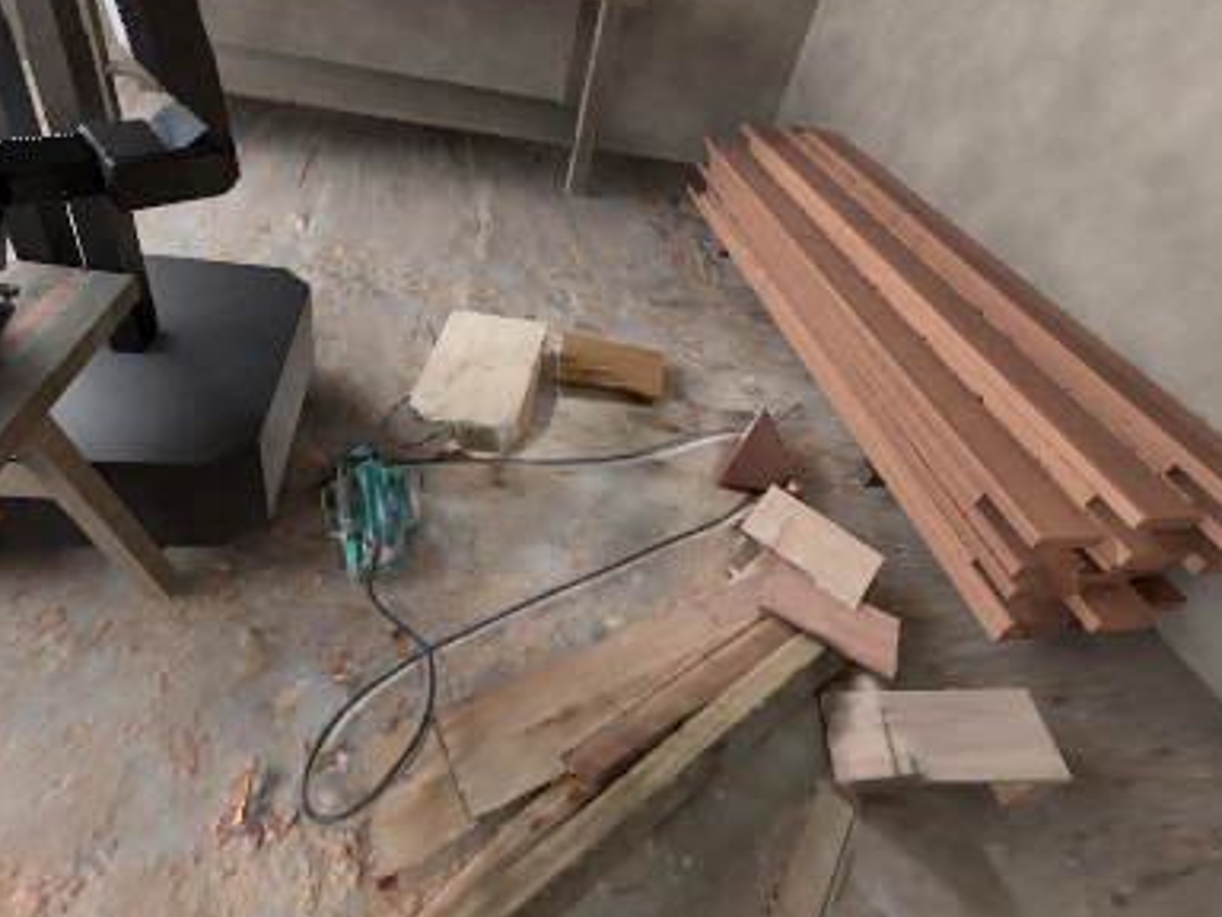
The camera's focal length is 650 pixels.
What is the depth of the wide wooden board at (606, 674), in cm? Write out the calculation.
Physical span: about 82.2 cm
Edges: (372, 819), (775, 570)
Span in pixels = sqrt((775 - 372)^2 + (819 - 570)^2) = 474 px
Distance = focal length * physical span / span in pixels = 650 * 82.2 / 474 = 112.7 cm
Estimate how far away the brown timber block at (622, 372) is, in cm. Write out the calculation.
Physical span: about 29.0 cm
Edges: (557, 363), (661, 378)
Span in pixels = sqrt((661 - 557)^2 + (378 - 363)^2) = 105 px
Distance = focal length * physical span / span in pixels = 650 * 29.0 / 105 = 179.5 cm
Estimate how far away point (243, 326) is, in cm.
128.9
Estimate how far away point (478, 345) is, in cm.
153.5
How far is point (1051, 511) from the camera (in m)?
1.314
